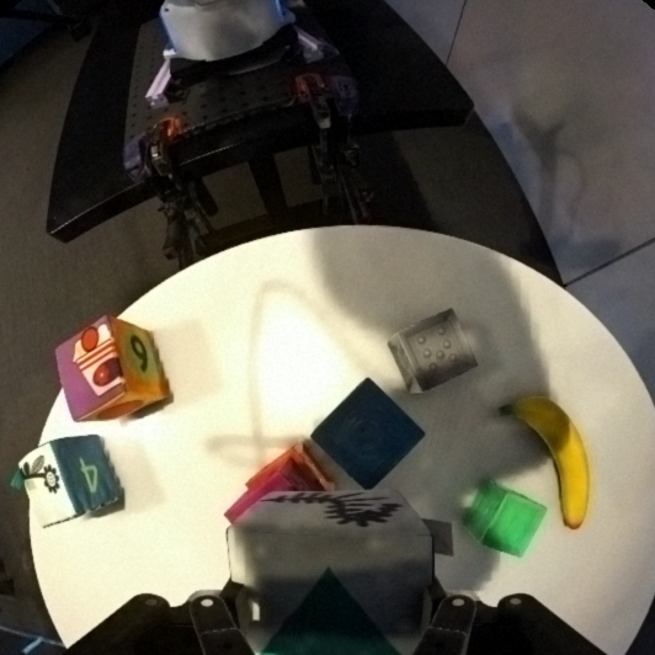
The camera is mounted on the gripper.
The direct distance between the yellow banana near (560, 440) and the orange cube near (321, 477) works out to 24.1 centimeters.
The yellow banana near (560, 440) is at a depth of 26.7 centimeters.
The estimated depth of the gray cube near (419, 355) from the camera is 27.2 centimeters.
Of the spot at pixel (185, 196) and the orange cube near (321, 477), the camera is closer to the orange cube near (321, 477).
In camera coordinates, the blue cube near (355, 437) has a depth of 20.8 centimeters.
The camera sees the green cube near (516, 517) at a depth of 23.9 centimeters.
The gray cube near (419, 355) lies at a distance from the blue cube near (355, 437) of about 9.9 centimeters.
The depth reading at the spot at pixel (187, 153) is 35.4 centimeters.
